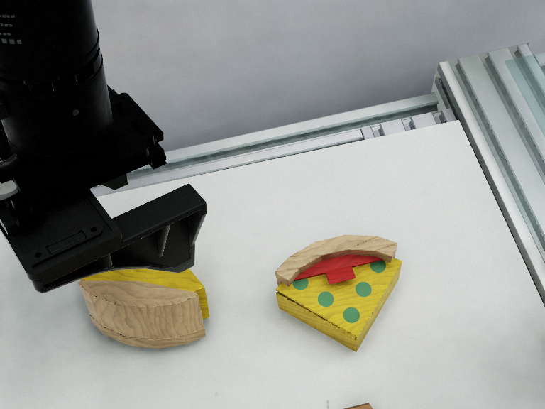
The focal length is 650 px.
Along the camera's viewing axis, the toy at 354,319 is 0.470 meters out.
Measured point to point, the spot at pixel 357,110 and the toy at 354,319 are 0.258 meters apart.
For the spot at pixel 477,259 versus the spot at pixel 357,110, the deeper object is the spot at pixel 357,110.
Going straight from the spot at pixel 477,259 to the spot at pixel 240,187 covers 0.210 meters.
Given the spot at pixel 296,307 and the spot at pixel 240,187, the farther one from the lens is the spot at pixel 240,187.
